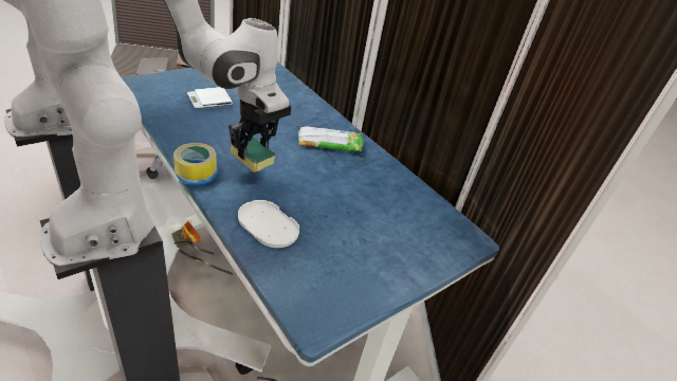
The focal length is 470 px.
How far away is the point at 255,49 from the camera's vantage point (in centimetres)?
100.1

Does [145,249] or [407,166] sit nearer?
[145,249]

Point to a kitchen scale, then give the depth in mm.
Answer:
(207, 98), 1521 mm

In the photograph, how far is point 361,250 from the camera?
1122 mm

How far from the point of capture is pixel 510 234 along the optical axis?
1.23 metres

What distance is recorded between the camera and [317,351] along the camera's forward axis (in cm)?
89.8

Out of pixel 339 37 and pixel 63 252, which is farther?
pixel 339 37

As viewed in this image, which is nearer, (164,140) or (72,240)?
(72,240)

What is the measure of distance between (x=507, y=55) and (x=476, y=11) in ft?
0.48

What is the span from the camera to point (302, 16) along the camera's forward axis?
1786 millimetres

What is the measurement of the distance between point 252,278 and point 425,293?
1.262 ft

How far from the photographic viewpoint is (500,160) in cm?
132.5

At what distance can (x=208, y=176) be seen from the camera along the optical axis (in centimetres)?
122.1

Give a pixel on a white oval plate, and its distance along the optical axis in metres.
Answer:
[264,229], 1.125 metres

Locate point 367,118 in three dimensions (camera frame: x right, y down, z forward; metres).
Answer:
(0.103, -0.257, 1.673)

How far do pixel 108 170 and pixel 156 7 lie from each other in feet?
5.54

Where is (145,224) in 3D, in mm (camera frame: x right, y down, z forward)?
(-422, 75, 1032)

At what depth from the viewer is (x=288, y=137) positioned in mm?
1451

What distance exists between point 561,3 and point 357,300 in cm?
82.4
